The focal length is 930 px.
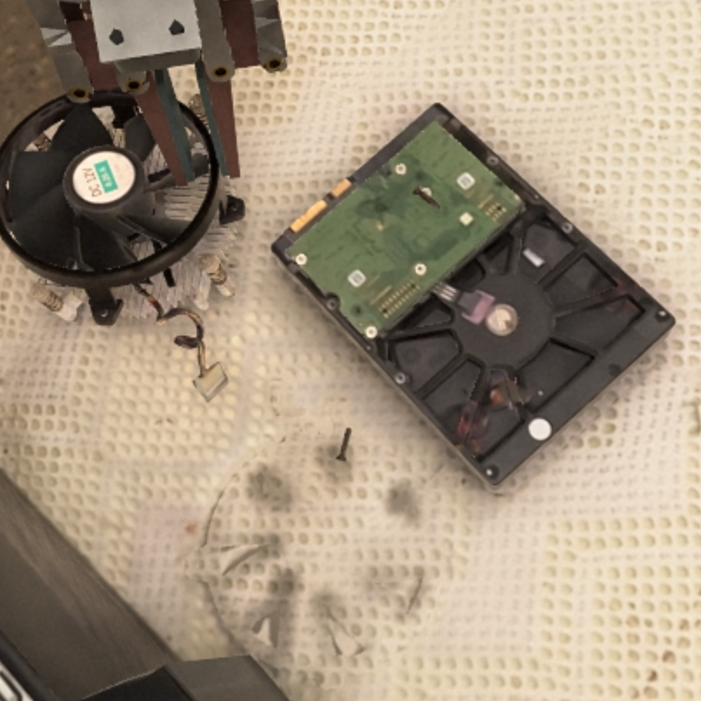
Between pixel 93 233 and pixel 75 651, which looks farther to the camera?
pixel 93 233

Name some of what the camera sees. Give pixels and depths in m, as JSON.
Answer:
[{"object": "black cpu fan", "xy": [51, 226], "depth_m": 0.388}, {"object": "black hard disk drive", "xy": [435, 305], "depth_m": 0.396}]

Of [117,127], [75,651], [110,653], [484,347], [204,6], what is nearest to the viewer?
[204,6]

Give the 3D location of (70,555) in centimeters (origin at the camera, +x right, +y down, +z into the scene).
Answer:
(-12.1, 8.9, 40.2)

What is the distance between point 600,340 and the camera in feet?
1.250

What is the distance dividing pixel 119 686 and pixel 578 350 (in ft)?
0.716

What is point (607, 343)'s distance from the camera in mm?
380

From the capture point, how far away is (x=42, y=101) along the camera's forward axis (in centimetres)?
141.9

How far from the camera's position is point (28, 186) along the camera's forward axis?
1.308ft

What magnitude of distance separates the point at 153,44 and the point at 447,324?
0.180 metres

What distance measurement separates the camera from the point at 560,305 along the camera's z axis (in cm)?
38.8

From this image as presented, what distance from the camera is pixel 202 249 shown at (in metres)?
0.413

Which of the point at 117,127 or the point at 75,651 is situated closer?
the point at 75,651

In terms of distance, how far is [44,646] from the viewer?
0.297 meters

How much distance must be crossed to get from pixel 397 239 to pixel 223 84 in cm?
10.5

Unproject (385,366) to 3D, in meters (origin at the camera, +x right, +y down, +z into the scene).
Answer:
(0.015, 0.007, 0.387)

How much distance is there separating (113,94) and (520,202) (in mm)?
181

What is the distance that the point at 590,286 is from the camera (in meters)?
0.388
